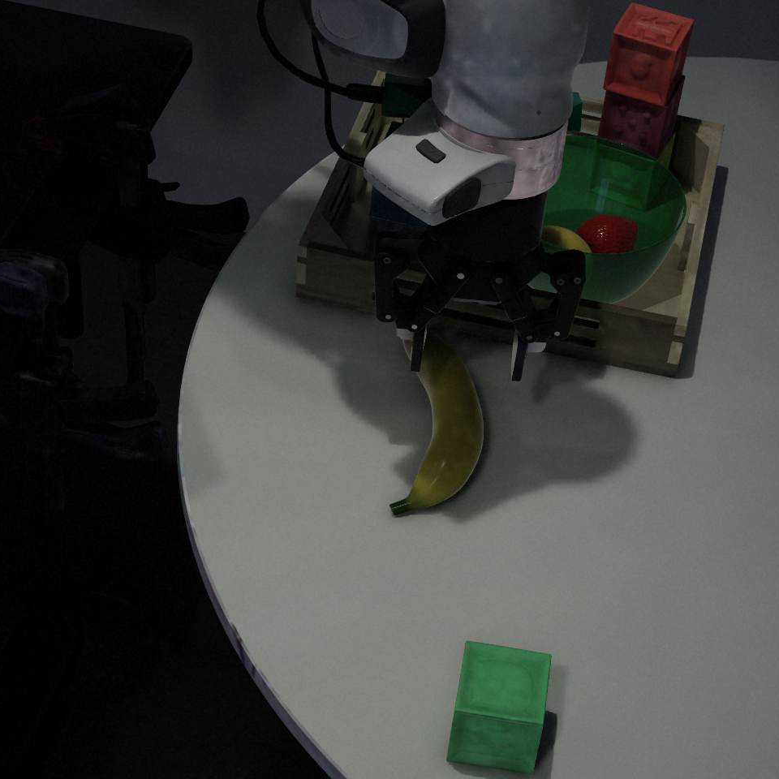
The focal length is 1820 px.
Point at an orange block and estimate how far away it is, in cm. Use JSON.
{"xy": [648, 55], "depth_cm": 145.1}
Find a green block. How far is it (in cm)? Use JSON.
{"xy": [498, 684], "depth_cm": 109.8}
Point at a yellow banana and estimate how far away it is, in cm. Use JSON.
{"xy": [454, 458], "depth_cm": 126.2}
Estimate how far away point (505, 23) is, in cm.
104.3
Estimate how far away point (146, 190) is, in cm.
149.1
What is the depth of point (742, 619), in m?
1.226
